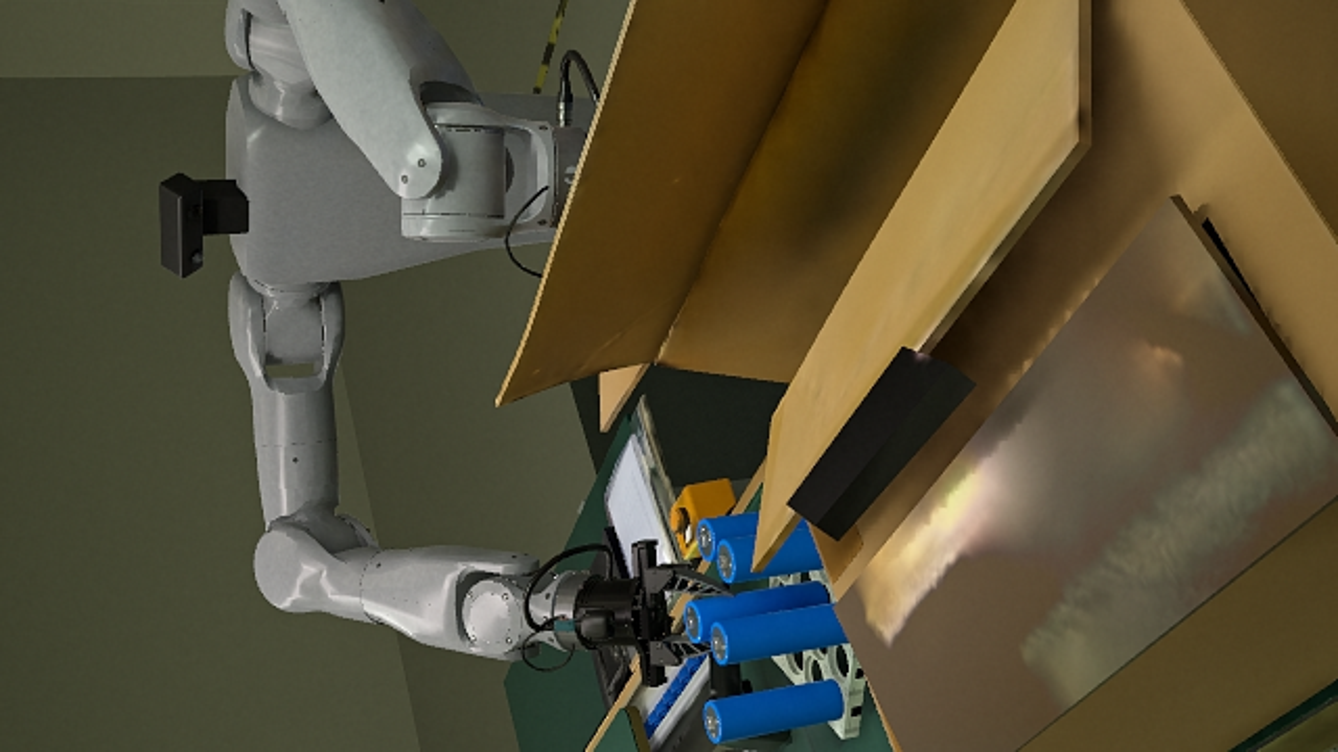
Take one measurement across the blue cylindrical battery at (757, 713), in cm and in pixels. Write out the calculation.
Actual size ~ 13.8 cm
Edge pixels: (704, 723), (842, 698)
Size in pixels = sqrt((842 - 704)**2 + (723 - 698)**2) = 140 px
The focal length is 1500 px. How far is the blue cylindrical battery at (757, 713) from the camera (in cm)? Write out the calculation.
Distance = focal length * actual size / size in pixels = 1500 * 13.8 / 140 = 147.9 cm
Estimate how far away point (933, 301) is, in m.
0.765
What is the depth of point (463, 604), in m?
1.568
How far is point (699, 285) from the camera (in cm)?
112.6
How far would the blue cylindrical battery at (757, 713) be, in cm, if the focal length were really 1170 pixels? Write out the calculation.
Distance = focal length * actual size / size in pixels = 1170 * 13.8 / 140 = 115.3 cm
